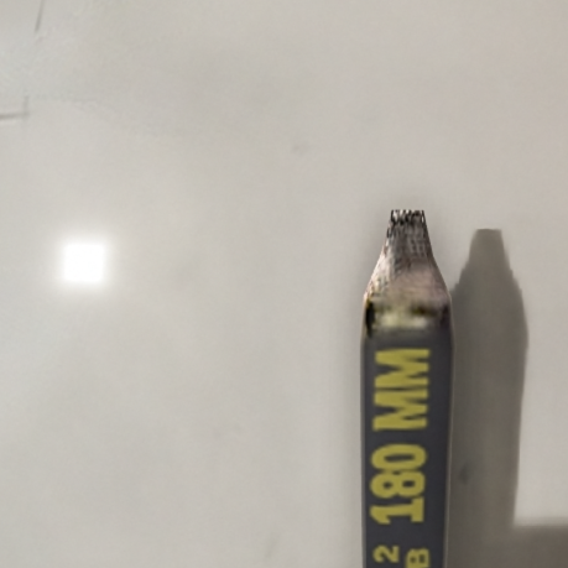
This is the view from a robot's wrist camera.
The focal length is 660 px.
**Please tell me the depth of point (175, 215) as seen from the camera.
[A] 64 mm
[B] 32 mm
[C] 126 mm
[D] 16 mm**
C

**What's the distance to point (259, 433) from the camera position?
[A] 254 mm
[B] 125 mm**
B

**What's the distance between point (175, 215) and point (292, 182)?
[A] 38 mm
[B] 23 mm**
B

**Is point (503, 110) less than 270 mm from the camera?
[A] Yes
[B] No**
A

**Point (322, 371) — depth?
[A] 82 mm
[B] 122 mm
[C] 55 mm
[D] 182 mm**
B

